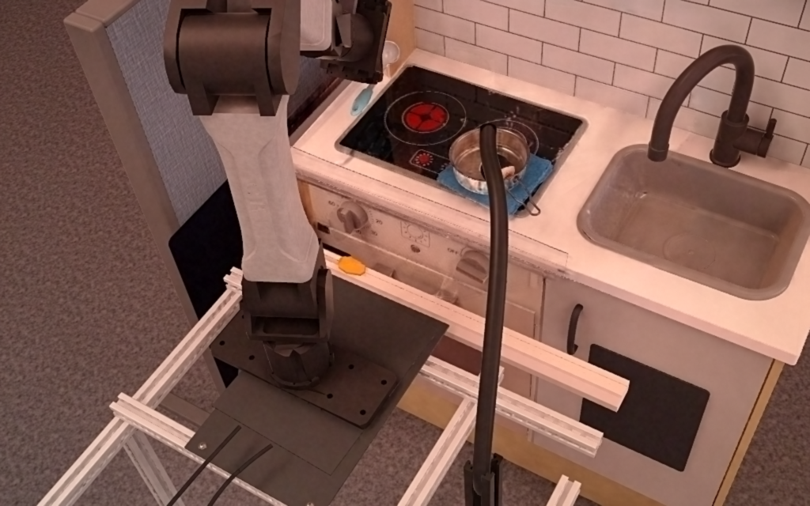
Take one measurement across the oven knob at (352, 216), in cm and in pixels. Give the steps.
Real size ≈ 4.2 cm
Opposite edges: (344, 200), (359, 229)
Apparent size = √((359 − 344)² + (229 − 200)²) = 33 px
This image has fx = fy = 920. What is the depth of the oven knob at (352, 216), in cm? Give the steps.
Depth = focal length × real size / apparent size = 920 × 4.2 / 33 = 117.1 cm
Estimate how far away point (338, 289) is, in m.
1.030
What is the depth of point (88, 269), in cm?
194.5
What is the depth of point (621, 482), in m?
1.329
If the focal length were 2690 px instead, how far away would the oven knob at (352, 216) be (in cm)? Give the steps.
Depth = focal length × real size / apparent size = 2690 × 4.2 / 33 = 342.4 cm
